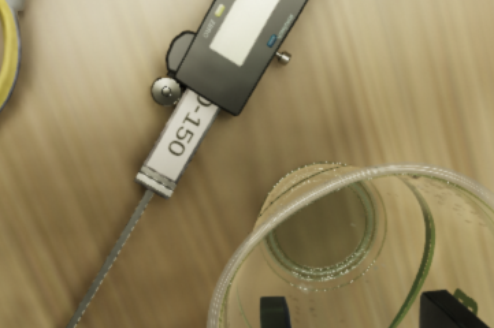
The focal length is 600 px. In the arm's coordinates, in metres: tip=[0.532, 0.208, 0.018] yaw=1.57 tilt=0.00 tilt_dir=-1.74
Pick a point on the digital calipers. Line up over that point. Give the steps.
Digital calipers: pixel (249, 40)
Where the gripper would land: (306, 226)
Offset right in the picture ~ -0.022 m
Offset up in the picture ~ 0.078 m
Picture right, in the arm's axes = (cos(yaw), sin(yaw)) = (cos(1.57), sin(1.57)) = (0.001, 1.000)
Picture up, in the arm's axes = (-sin(yaw), cos(yaw)) = (-1.000, 0.001)
Move = offset right * picture right + offset up * picture up = -0.022 * (0.001, 1.000) + 0.078 * (-1.000, 0.001) = (-0.078, -0.022) m
Goal = tip + move = (0.532, 0.208) + (-0.078, -0.022) = (0.454, 0.186) m
Length of the move = sqrt((-0.078)**2 + (-0.022)**2) = 0.081 m
Lined up to begin with (within 0.02 m)? 0.081 >= 0.02, so no
